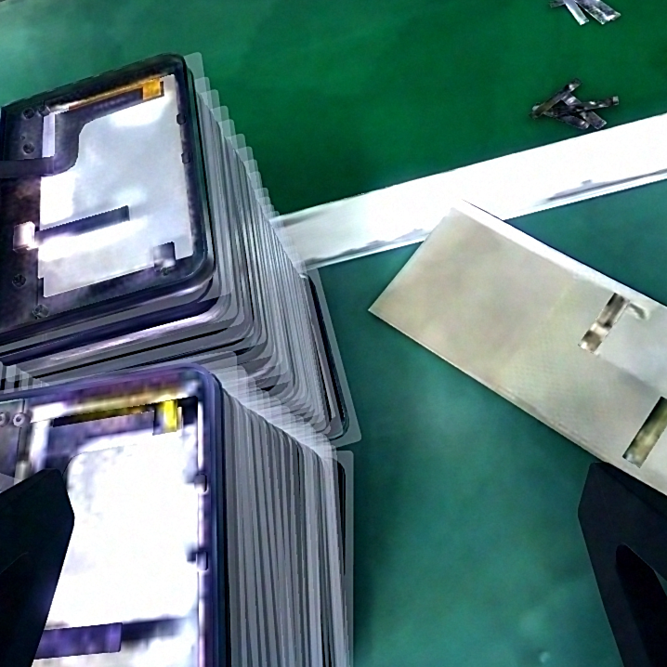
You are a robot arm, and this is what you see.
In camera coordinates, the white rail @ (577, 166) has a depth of 399 millimetres.
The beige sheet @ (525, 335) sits 354 millimetres from the camera.
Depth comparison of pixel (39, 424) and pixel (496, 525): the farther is pixel (496, 525).
